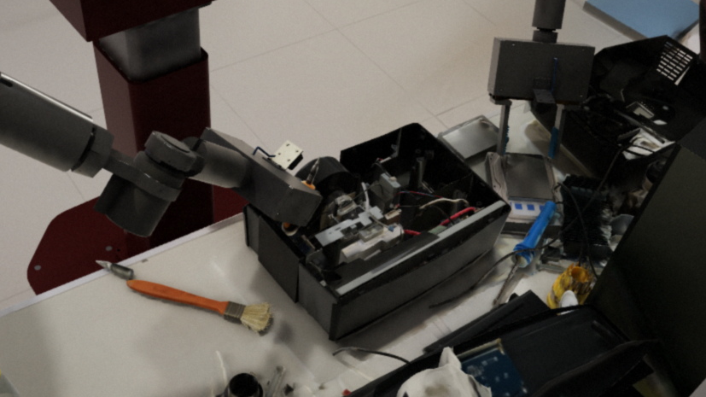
Question: How far off is pixel (657, 285) from the orange handled bristle brush at (228, 310)?
A. 846 mm B. 213 mm C. 337 mm D. 534 mm
Answer: D. 534 mm

Question: How far off is the white rag at (452, 396) from the blue soldering iron at (529, 238)?
A. 2978 mm B. 377 mm C. 751 mm D. 1496 mm
Answer: B. 377 mm

Question: How far off is pixel (573, 277) from the black cover at (565, 381)?
A. 40 mm B. 232 mm C. 129 mm D. 72 mm
Answer: B. 232 mm

Question: How far off is pixel (61, 7) from pixel (41, 104)?
A. 416 mm B. 2286 mm C. 735 mm D. 1296 mm
Answer: A. 416 mm

Question: How far off is pixel (604, 201) from pixel (141, 2)?
A. 1624 mm B. 746 mm
Answer: B. 746 mm

Question: How far away does the orange handled bristle brush at (228, 310) sit from the point where this was shot?
A. 615 mm B. 1043 mm C. 213 mm D. 362 mm
Answer: B. 1043 mm

Question: Which is more close to camera, pixel (41, 104) or the white rag at (452, 396)?
A. the white rag at (452, 396) B. pixel (41, 104)
Answer: B. pixel (41, 104)

